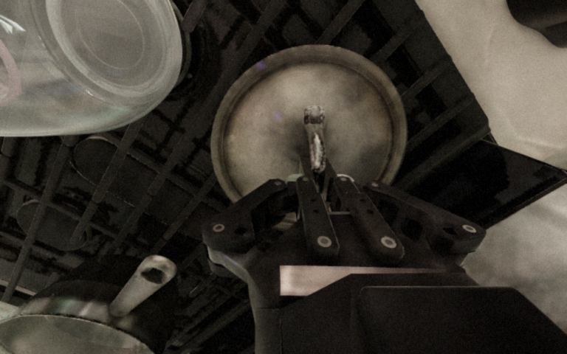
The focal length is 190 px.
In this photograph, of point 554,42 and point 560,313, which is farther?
point 554,42

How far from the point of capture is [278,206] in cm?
12.2

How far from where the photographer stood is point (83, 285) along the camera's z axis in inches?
9.29

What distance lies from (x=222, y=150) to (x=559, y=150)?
44.5 cm

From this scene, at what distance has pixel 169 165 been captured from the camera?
0.768 ft

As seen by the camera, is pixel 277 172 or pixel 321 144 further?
pixel 277 172

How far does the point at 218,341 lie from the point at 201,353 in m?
0.069

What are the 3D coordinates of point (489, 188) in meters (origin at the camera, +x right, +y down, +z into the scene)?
(0.224, 0.012, 0.207)

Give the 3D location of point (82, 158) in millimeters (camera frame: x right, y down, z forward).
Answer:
(-280, -25, 265)

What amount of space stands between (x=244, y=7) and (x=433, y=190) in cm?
31.6

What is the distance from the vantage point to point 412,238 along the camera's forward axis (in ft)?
0.353

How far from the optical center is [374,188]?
4.64 inches

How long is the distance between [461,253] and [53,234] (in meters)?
0.535

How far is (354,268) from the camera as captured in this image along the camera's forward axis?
0.223 ft

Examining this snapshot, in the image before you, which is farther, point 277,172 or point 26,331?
point 26,331

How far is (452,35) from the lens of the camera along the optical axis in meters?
0.203

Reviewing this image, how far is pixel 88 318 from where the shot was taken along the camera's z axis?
212mm
